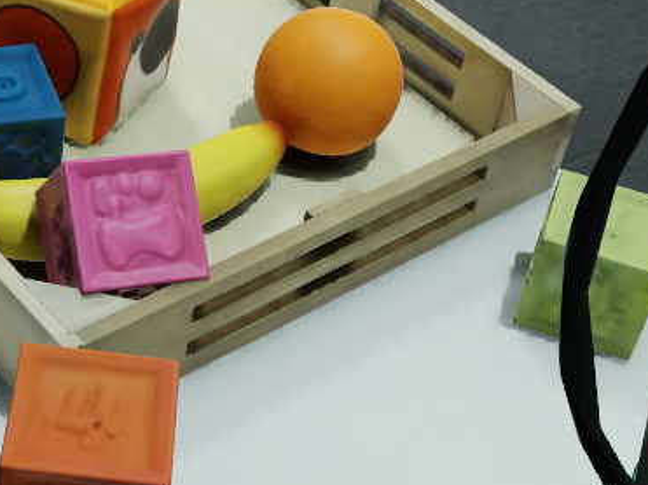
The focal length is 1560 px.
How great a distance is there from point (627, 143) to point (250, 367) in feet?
1.305

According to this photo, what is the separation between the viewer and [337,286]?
27.47 inches

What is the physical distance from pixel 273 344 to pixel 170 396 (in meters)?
0.178

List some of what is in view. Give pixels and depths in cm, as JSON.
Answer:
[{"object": "pink block", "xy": [96, 225], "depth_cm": 61.1}, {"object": "multicolored cube", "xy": [112, 21], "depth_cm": 69.7}, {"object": "orange fruit", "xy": [332, 84], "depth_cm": 72.4}, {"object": "orange-red block", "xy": [86, 463], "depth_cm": 47.7}]

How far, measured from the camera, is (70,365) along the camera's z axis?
19.92 inches

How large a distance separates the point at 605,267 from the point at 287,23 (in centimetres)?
19.0

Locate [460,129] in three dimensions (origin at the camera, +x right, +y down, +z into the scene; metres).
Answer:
(0.069, -0.058, 0.807)

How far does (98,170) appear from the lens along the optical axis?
61.5 centimetres

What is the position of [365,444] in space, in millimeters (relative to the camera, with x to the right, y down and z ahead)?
(17, 83, 645)

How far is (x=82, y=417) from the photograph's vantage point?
19.32 inches

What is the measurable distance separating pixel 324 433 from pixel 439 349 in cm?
7.7

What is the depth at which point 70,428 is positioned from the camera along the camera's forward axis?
0.486m

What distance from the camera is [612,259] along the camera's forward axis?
0.676 m

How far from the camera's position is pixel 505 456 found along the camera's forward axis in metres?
0.655

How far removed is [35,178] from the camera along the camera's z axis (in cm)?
69.8
